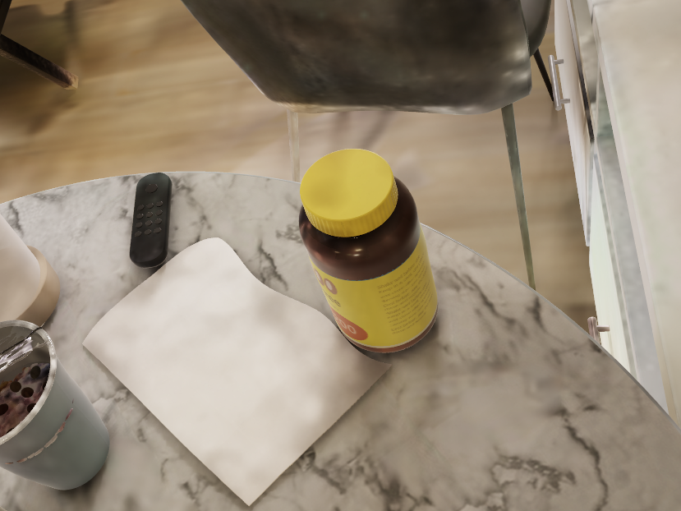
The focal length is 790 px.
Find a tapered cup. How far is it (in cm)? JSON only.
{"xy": [39, 453], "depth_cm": 54.4}
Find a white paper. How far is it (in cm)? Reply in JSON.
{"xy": [239, 370], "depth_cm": 62.9}
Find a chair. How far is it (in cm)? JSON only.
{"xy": [385, 46], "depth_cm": 101.4}
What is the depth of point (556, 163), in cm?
156.2
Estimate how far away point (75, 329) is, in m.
0.708
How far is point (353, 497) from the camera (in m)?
0.544
